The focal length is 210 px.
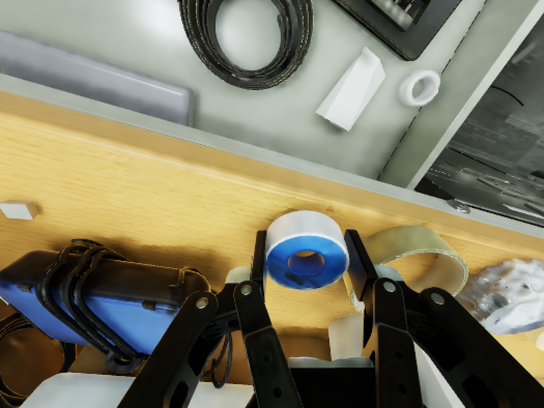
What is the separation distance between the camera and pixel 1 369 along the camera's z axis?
19.9 cm

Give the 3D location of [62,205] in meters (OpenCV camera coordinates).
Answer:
(-0.141, 0.001, 0.148)

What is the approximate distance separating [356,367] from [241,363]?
0.179 m

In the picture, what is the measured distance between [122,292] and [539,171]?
1926mm

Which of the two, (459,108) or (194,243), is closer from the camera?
(194,243)

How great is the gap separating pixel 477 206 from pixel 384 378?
26.6 centimetres

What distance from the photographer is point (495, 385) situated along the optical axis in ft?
0.218

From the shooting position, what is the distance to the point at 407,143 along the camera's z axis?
25.7 cm

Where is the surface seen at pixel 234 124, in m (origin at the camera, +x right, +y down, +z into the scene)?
(-0.045, -0.100, 0.264)

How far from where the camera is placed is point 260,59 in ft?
0.742

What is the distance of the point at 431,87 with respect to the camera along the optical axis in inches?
8.72

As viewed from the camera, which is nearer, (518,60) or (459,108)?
(459,108)

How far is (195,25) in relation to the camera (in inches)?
7.85

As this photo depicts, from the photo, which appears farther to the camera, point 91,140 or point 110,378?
point 110,378

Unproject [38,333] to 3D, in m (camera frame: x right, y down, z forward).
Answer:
(-0.243, 0.136, 0.230)

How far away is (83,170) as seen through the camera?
0.437ft

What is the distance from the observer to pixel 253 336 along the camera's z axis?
76 millimetres

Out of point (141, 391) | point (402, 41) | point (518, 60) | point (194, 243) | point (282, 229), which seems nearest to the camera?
point (141, 391)

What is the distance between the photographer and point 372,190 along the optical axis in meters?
0.182

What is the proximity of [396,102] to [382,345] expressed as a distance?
0.269 m

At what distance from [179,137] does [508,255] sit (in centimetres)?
28.3

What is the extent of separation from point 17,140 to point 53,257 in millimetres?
75

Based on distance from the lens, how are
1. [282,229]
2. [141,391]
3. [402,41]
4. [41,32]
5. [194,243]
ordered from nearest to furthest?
[141,391]
[282,229]
[194,243]
[402,41]
[41,32]
